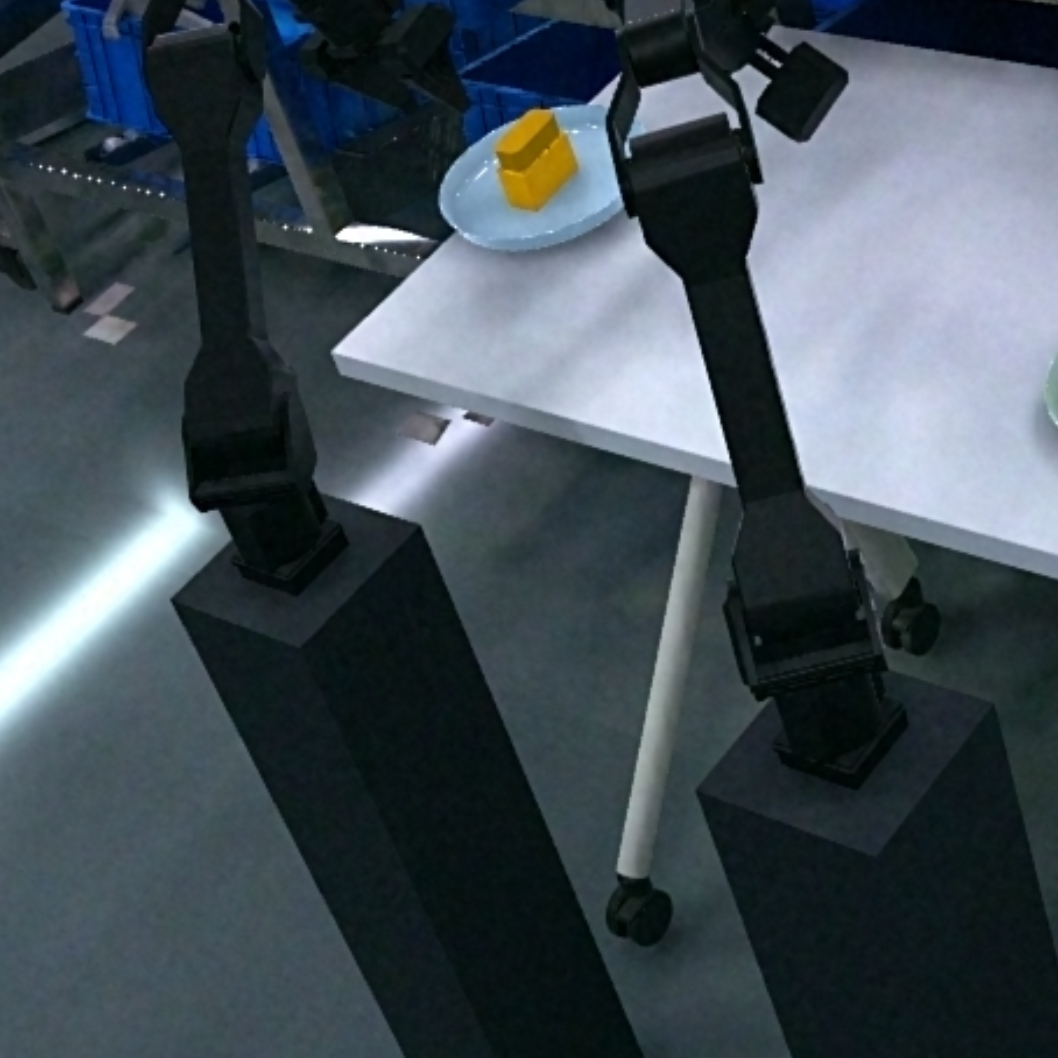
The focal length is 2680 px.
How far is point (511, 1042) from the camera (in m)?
2.25
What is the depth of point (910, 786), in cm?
166.4
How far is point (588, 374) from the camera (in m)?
2.06
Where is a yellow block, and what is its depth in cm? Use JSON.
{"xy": [548, 147], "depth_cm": 222.4}
